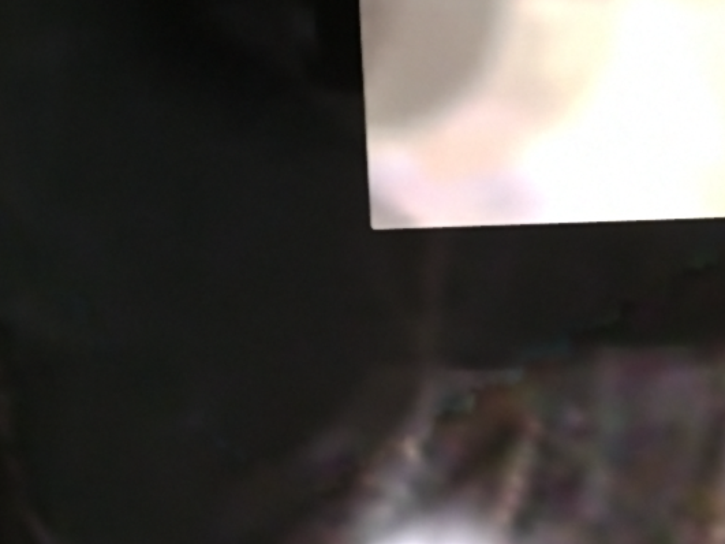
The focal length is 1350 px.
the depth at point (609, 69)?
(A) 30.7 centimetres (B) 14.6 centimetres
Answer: B
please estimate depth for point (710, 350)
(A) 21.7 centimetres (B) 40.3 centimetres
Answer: A
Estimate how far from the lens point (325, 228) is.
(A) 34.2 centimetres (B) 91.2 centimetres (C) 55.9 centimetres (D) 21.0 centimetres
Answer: D
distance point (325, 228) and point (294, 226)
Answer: 0.5 centimetres.
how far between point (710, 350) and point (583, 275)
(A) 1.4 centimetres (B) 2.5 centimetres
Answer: B
